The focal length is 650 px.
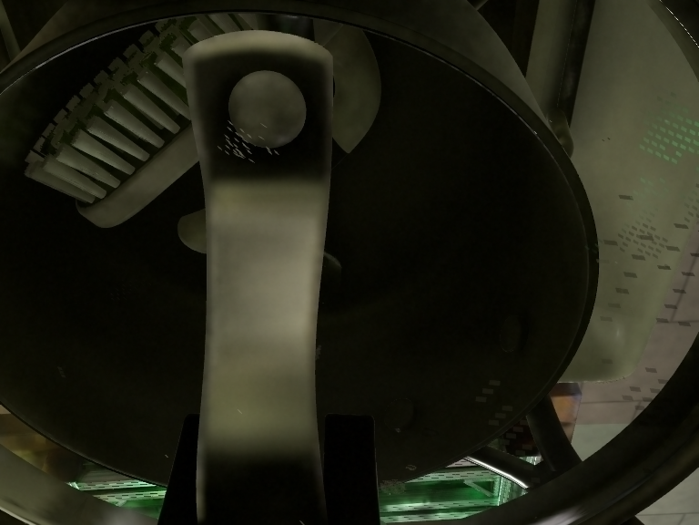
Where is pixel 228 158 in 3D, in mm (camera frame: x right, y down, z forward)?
(-15, -13, 80)

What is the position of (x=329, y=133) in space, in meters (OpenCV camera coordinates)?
(-0.002, -0.015, 0.079)

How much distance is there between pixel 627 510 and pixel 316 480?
0.321ft

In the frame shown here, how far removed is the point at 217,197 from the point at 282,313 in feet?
0.057

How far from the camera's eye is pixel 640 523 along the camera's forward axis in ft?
0.692

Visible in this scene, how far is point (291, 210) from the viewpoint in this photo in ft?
0.264

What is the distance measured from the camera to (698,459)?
0.129 m

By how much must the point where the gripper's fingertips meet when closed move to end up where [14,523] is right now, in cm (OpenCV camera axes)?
(-6.4, 2.8, 4.5)

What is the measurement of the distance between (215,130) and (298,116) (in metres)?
0.011

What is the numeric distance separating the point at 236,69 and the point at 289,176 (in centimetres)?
1.4

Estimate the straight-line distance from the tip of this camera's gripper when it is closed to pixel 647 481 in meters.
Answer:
0.083

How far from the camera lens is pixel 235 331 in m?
0.074

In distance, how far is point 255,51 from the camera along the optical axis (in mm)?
73

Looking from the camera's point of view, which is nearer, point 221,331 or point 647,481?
point 221,331

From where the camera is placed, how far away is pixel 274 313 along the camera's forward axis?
7.5cm

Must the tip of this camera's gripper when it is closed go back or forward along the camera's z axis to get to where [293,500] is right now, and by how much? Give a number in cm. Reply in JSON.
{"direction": "back", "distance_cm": 2.8}

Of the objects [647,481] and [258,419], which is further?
[647,481]

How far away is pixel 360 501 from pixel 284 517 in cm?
1.2

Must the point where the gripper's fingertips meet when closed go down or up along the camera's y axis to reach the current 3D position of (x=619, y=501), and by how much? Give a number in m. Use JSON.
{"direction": "down", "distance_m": 0.022}

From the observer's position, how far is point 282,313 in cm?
7.5

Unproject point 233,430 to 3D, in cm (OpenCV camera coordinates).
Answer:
(-1.3, 1.8, 7.1)

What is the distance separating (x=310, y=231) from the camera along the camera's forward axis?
0.080 meters

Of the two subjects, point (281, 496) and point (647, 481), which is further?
point (647, 481)

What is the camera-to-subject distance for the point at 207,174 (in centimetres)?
8.1
